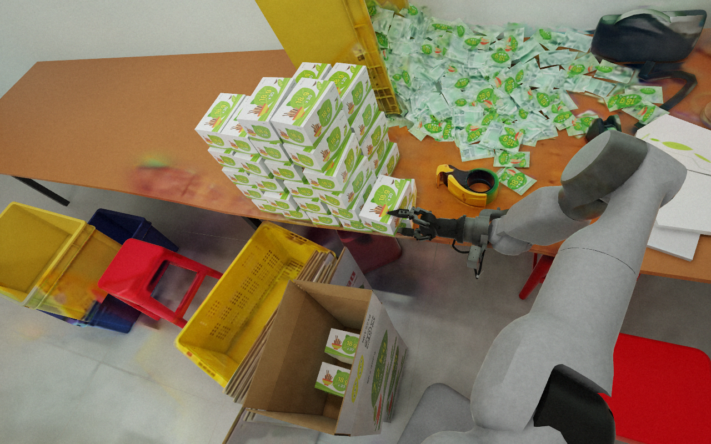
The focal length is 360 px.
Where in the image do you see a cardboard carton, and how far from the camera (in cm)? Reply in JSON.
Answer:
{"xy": [293, 339], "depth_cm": 92.4}

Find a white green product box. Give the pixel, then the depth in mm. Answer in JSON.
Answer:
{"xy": [311, 156], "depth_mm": 811}

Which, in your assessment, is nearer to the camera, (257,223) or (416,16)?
(416,16)

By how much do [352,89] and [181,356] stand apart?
62.68 inches

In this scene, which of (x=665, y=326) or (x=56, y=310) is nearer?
(x=665, y=326)

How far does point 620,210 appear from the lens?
44.6cm

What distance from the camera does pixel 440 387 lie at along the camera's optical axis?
1.184 m

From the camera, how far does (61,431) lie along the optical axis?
173.9 cm

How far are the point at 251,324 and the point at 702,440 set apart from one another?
1.500 meters

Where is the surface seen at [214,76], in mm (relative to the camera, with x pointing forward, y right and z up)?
(1742, -688, 710)

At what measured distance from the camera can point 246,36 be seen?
170.7 cm

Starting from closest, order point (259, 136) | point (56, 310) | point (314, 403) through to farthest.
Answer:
point (259, 136), point (314, 403), point (56, 310)

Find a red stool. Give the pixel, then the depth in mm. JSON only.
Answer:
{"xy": [140, 260], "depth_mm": 1564}

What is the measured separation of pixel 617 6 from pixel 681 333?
116.8 centimetres

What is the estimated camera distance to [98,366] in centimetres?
187.1

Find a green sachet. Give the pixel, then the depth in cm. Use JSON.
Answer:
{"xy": [505, 176], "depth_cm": 104.7}

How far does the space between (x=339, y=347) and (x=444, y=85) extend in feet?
3.046

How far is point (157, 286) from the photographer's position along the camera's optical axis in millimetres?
2035

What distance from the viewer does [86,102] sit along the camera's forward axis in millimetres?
1947

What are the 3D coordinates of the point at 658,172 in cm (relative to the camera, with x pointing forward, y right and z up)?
(45.1, 38.3, 6.2)

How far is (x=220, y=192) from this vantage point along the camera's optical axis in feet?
4.361
